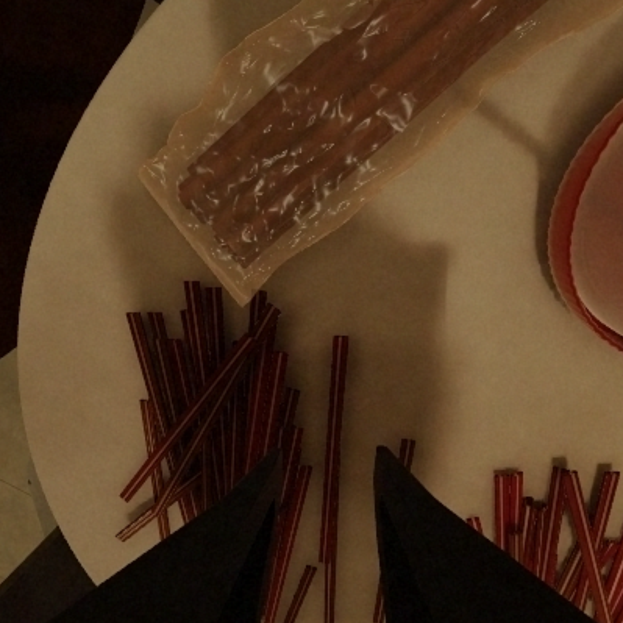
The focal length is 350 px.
Operator: Find the depth of the point at x=19, y=36. Tell me briefly.
Robot: 28.1 centimeters, roughly.
Operator: Estimate the left/right move needed to align the gripper with the point at x=19, y=36. Tell me briefly.
Robot: 25.4 centimeters to the left, approximately.
Operator: Up or down, and how much, to bring the fingers in line with the point at x=19, y=36 in the wrist camera picture? Tell me briefly.
Robot: The point at x=19, y=36 is 19.0 centimeters up.
